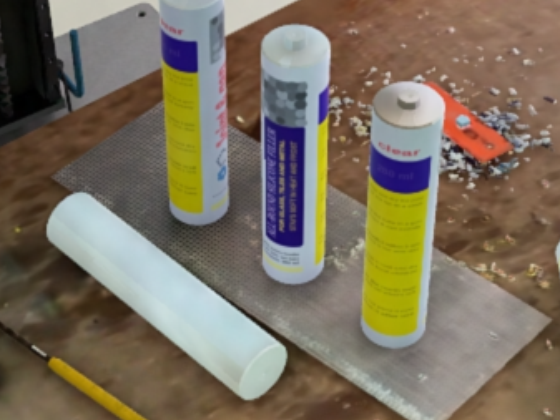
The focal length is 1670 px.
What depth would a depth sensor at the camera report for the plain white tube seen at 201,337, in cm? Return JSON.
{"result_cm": 119}

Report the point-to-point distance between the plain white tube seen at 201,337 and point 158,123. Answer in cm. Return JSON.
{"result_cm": 27}

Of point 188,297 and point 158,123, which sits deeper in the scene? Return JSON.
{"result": "point 158,123"}

